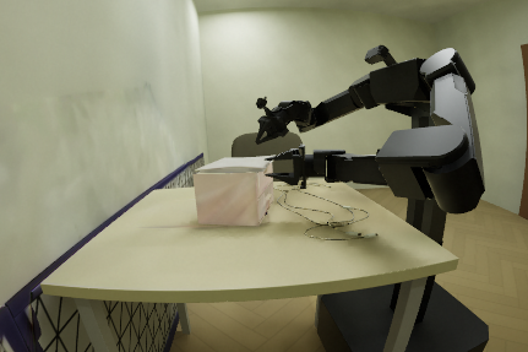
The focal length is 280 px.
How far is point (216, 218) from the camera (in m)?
0.71
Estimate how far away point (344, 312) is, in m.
1.01
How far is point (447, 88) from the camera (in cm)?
41.5
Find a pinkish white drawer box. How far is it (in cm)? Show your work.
Position in the image: (245, 205)
Edge pixels: (232, 172), (238, 225)
Size in pixels = sqrt((238 - 232)**2 + (225 - 172)**2) = 53 px
Real size ~ 13.2 cm
Distance = focal length * real size / size in pixels = 280 * 13.2 / 53 = 69.7 cm
